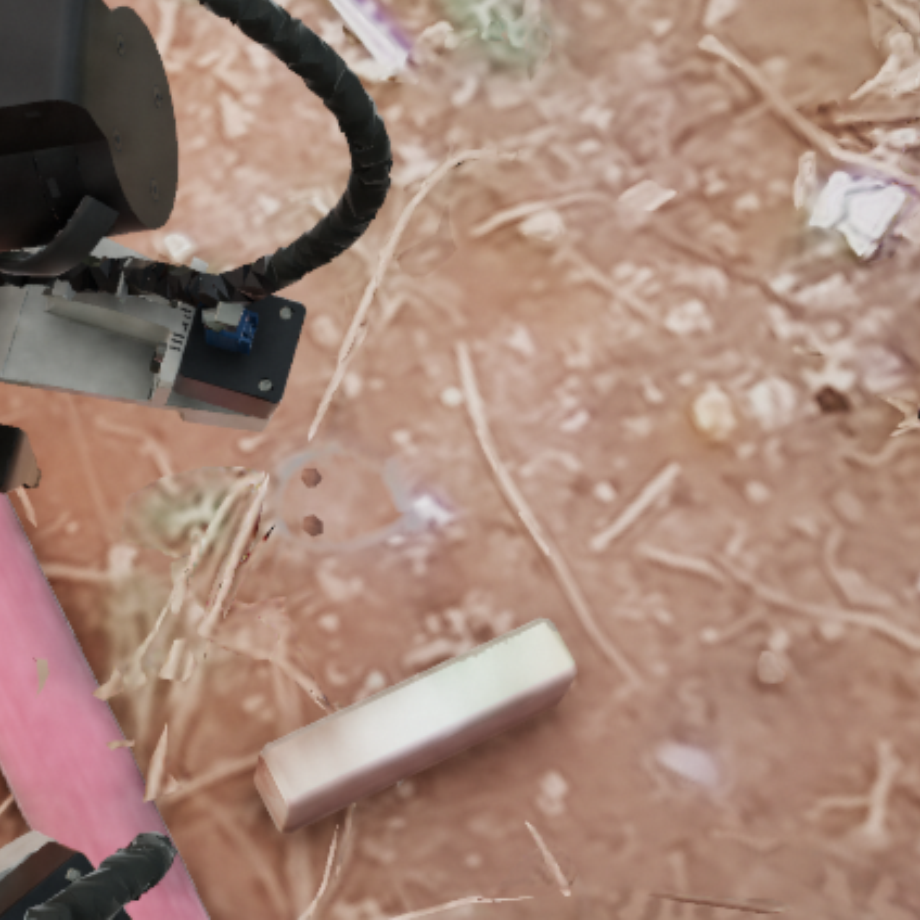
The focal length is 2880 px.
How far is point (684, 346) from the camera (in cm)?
104.6
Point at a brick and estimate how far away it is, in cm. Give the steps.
Location: (382, 747)
Edge pixels: (260, 797), (568, 650)
Size in pixels = sqrt((568 - 260)**2 + (797 - 650)**2) = 341 px
Physical size ~ 11.3 cm
Depth = focal length * physical size / size in pixels = 2880 * 11.3 / 341 = 95.4 cm
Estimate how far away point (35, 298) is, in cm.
80.6
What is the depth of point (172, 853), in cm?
60.4
